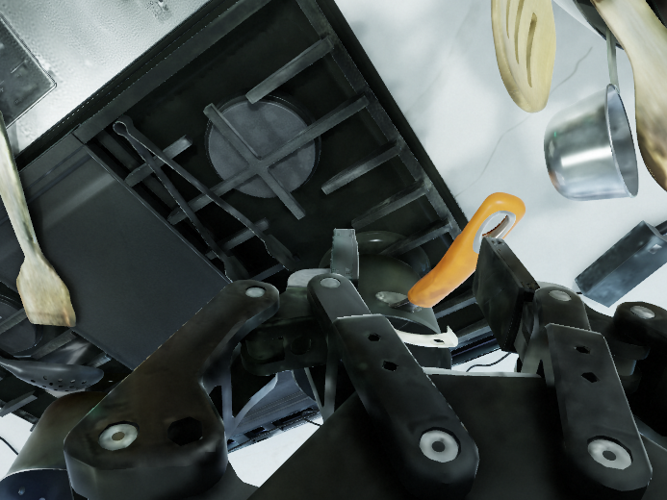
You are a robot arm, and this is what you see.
What distance separates the black slotted spoon at (25, 372) from the cast iron grate at (239, 12)? Use mm.
About 545 millimetres.
How far into the scene is the slotted wooden spoon at (522, 67), counting from the camera? Use mm.
About 208 millimetres.
Let me know the depth of the cast iron grate at (239, 12). Use mm.
About 401 millimetres.
Say how far the light wooden spatula at (55, 306) is from the metal ladle at (602, 155). Use mm.
About 617 millimetres.
distance camera the metal ladle at (602, 155)
Use mm.
About 261 millimetres.
How far does the light wooden spatula at (55, 306) lie from the point of view of this shot? Use mm.
About 612 millimetres.
Can you estimate how far the spot at pixel (393, 221) is from the slotted wooden spoon at (522, 67)? Use mm.
About 396 millimetres.
